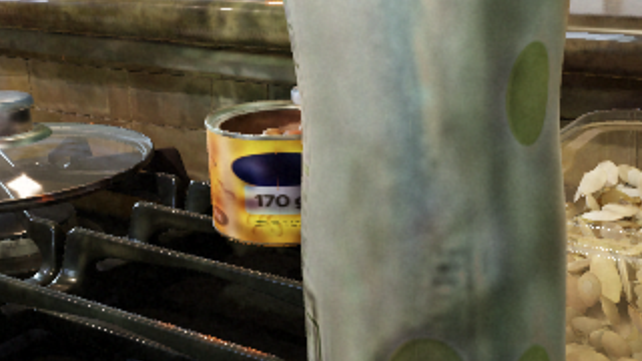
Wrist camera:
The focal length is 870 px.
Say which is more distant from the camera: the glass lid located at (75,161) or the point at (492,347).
the glass lid located at (75,161)
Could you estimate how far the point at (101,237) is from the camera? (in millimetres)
502 millimetres
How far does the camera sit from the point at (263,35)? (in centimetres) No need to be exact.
64 centimetres
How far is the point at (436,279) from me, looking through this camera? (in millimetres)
145 millimetres
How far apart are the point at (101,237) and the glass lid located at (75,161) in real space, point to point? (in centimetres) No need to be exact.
10 centimetres
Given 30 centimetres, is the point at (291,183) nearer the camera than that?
no
